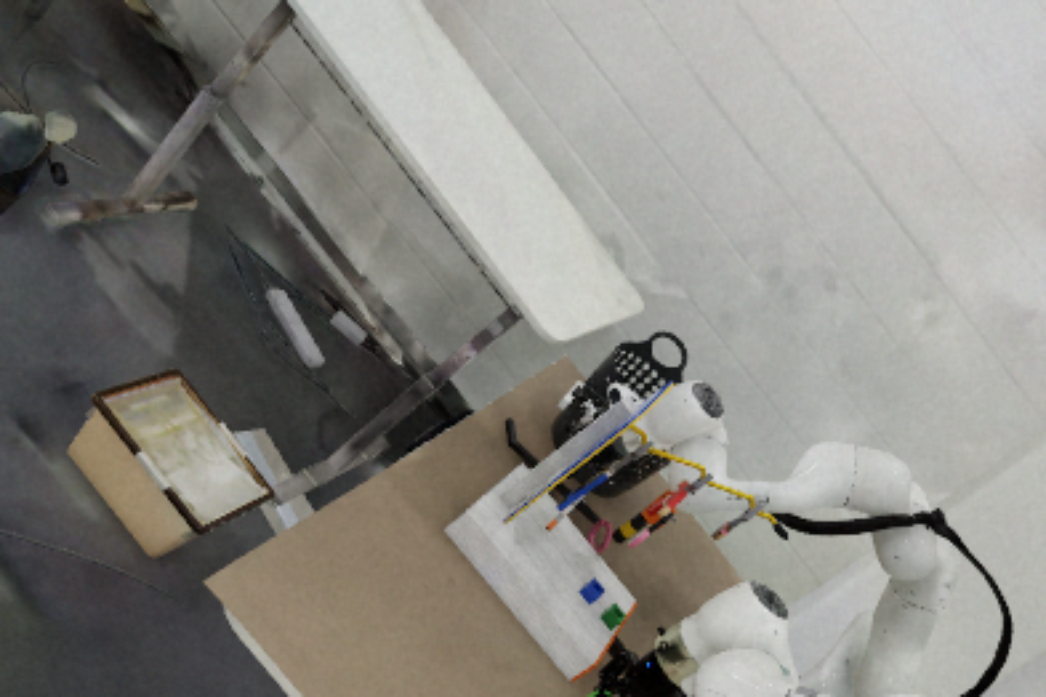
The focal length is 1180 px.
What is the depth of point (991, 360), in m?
3.26
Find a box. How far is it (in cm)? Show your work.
Location: (161, 477)
Opposite edges: (106, 388), (215, 526)
Apparent span = √((215 − 106)² + (526 − 388)²) = 176 px
Physical span ≈ 36.0 cm
Distance = focal length × physical span / apparent span = 1180 × 36.0 / 176 = 241.4 cm
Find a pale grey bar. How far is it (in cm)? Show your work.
Location: (307, 352)
Opposite edges: (272, 290), (317, 366)
Apparent span = √((317 − 272)² + (366 − 290)²) = 88 px
Physical span ≈ 25.5 cm
Distance = focal length × physical span / apparent span = 1180 × 25.5 / 88 = 341.9 cm
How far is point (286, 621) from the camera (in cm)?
142.3
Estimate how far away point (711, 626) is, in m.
1.57
